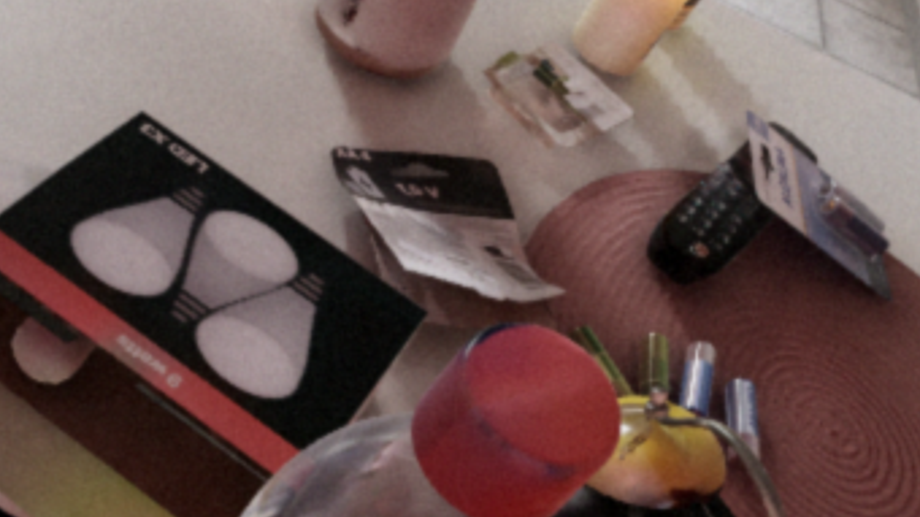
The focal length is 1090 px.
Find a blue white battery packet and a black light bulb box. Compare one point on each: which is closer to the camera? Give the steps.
Blue white battery packet: at (780, 201), depth ≈ 64.2 cm
Black light bulb box: at (225, 377), depth ≈ 38.9 cm
Compare the depths: 38.9 < 64.2
Closer to the camera: black light bulb box
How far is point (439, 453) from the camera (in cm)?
19.6
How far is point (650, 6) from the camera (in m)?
0.696
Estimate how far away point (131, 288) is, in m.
0.401
